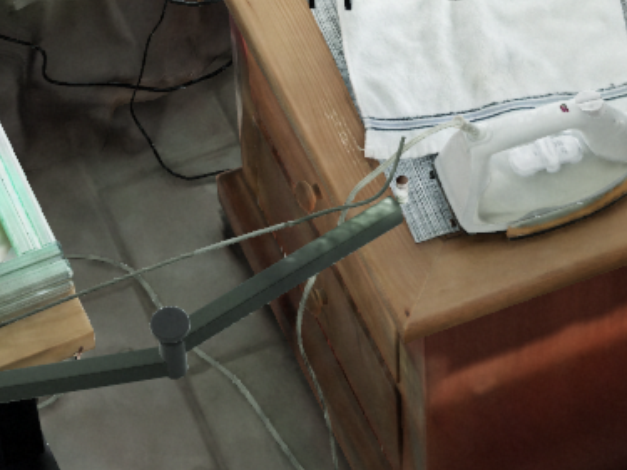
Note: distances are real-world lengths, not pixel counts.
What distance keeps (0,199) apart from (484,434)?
2.181 feet

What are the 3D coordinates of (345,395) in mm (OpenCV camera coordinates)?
(37, 188, 4784)

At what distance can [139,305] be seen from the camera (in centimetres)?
500.5

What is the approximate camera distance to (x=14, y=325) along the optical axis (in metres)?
4.126

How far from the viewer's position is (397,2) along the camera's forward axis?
4452 mm

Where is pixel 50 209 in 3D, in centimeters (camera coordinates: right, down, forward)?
(-32.7, -3.1, 509.3)

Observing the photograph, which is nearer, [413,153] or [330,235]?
[330,235]

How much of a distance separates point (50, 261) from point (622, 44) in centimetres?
69.8

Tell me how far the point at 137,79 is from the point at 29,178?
18.7cm

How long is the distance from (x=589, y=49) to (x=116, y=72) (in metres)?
0.852

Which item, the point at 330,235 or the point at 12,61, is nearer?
the point at 330,235

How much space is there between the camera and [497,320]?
171.04 inches

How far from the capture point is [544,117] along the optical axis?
4209mm

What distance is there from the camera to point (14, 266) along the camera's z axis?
412.1cm

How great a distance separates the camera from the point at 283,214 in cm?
479.2

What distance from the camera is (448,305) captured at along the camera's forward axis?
4.233 meters
